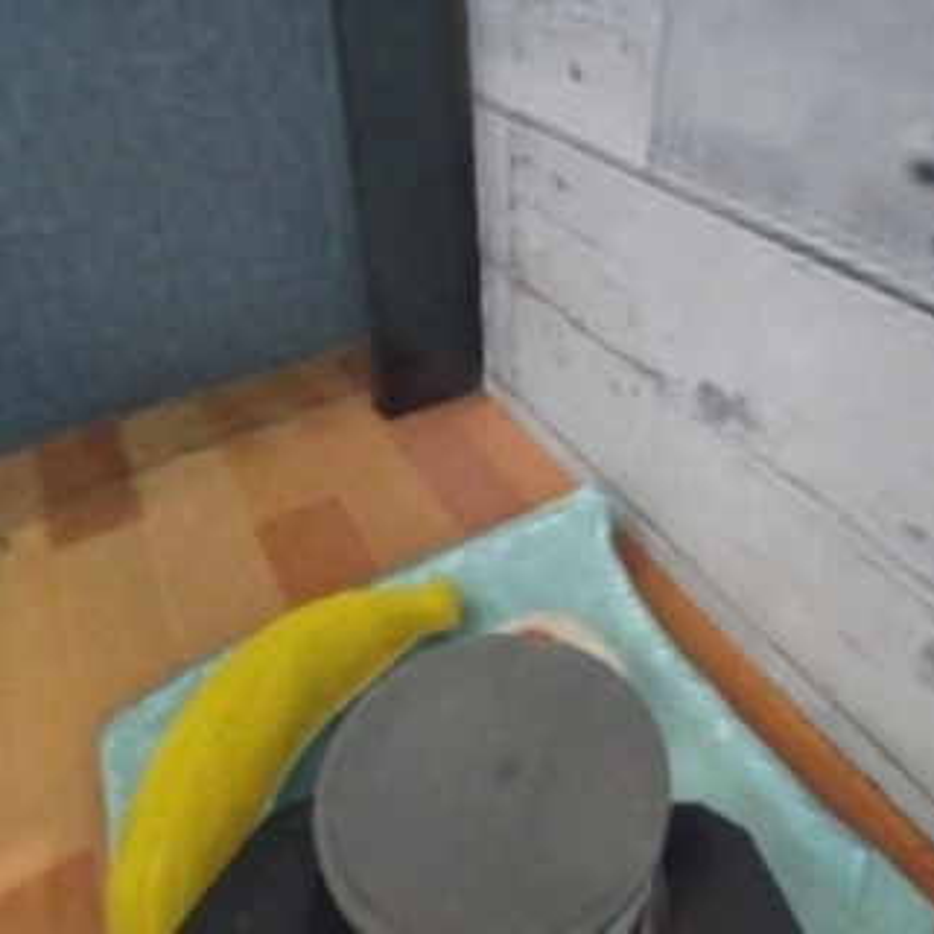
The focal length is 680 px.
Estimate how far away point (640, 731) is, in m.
0.087
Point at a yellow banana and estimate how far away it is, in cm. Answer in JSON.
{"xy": [278, 704], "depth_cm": 14.9}
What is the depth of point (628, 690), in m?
0.092
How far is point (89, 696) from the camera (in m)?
0.187
